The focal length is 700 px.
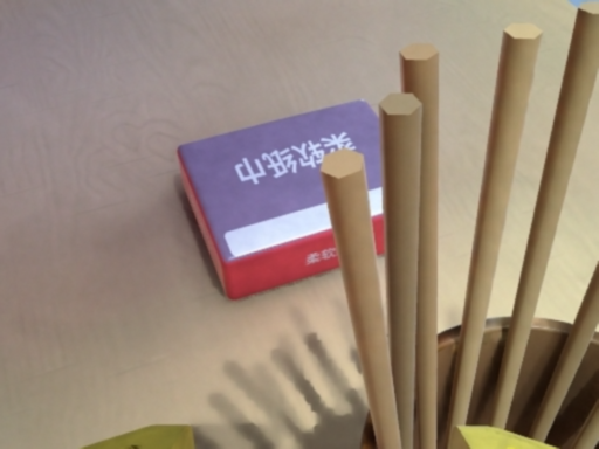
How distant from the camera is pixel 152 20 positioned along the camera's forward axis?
0.594 metres

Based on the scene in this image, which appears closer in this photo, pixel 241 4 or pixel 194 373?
pixel 194 373

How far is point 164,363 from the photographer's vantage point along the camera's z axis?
36.2 centimetres

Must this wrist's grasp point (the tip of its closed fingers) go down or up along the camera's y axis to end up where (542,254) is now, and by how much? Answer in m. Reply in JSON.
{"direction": "up", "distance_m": 0.023}

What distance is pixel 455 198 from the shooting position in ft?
1.440

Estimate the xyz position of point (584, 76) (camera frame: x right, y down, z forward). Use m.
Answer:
(0.062, -0.032, 0.154)

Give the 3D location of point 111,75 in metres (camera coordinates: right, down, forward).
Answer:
(-0.144, -0.114, 0.540)

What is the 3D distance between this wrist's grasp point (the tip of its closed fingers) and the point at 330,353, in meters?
0.272

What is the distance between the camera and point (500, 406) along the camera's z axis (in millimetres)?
226

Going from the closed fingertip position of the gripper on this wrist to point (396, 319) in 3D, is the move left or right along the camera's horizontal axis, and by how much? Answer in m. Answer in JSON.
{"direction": "right", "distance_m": 0.020}

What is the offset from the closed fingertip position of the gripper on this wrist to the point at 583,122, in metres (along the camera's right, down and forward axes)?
(0.062, -0.055, 0.067)

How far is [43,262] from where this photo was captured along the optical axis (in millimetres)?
411

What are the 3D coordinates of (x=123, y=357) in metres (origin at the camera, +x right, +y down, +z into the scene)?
(-0.091, 0.069, 0.365)

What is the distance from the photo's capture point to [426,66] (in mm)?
136

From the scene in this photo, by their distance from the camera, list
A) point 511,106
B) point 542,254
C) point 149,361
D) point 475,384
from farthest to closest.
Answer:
point 149,361, point 475,384, point 542,254, point 511,106

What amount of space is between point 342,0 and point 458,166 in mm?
226

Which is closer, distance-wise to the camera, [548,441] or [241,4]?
[548,441]

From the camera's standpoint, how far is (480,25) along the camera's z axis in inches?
22.67

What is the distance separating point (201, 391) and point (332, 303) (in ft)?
0.280

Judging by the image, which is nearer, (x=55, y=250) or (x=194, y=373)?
(x=194, y=373)

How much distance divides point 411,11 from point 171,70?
20.9 cm

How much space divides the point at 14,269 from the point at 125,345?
0.299ft

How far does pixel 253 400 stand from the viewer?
1.135 feet

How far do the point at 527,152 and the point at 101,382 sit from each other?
0.992 feet

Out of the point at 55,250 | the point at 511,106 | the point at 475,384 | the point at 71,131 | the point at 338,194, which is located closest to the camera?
the point at 338,194

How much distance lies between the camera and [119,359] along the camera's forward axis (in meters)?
0.364

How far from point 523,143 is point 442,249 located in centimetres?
11.5
